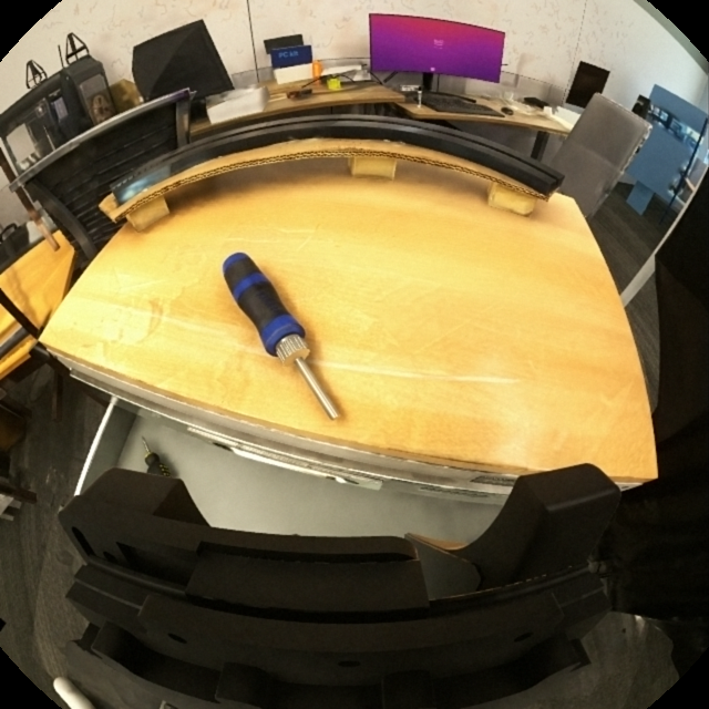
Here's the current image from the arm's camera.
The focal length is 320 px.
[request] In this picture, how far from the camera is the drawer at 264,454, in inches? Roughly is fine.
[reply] 11 in
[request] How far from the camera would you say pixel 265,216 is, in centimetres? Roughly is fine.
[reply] 35 cm
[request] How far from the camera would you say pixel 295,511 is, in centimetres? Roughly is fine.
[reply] 37 cm
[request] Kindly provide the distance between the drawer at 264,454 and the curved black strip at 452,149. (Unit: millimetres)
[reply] 422 mm
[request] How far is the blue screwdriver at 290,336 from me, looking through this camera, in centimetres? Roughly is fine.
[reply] 23 cm
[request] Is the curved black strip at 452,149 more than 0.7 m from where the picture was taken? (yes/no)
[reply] no
